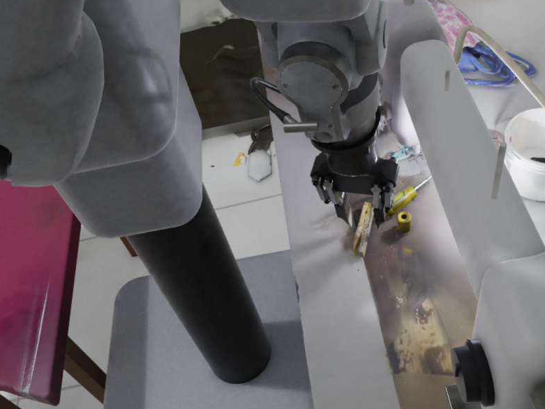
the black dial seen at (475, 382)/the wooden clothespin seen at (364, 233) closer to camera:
The black dial
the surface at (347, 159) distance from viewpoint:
560 millimetres
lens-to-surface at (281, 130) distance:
859 millimetres
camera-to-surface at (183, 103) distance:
700 millimetres
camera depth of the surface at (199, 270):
854 millimetres
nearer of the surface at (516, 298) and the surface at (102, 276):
The surface at (516, 298)
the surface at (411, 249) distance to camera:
690 millimetres
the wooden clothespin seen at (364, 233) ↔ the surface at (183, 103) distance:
270 millimetres
